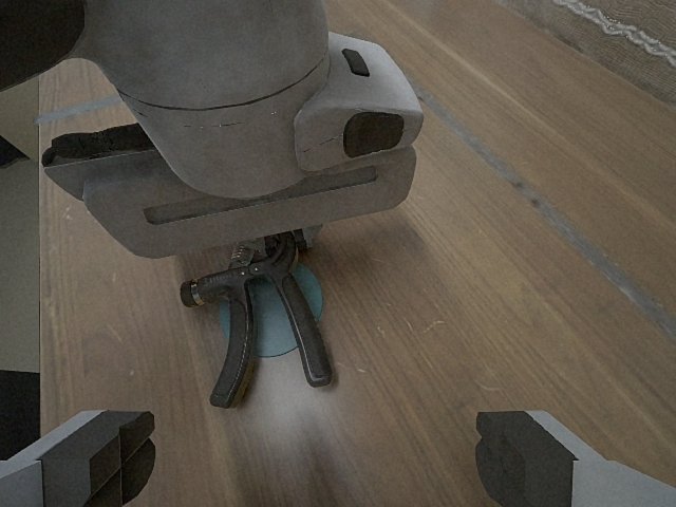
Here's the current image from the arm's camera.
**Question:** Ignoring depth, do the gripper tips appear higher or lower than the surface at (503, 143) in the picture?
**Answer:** lower

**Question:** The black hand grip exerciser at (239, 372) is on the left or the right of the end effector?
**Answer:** left

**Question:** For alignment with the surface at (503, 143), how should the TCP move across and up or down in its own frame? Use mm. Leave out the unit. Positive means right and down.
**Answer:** (+203, -165)

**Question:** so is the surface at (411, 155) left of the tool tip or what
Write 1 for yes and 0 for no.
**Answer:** 0

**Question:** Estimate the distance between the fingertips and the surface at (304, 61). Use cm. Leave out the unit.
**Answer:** 11.5

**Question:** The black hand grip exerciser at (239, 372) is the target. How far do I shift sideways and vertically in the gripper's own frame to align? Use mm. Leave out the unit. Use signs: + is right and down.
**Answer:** (-63, +43)

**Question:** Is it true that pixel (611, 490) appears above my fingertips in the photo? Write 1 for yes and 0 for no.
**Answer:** 0

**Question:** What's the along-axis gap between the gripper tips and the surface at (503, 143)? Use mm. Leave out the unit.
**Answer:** 268

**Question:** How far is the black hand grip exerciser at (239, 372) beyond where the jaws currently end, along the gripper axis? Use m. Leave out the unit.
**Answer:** 0.121

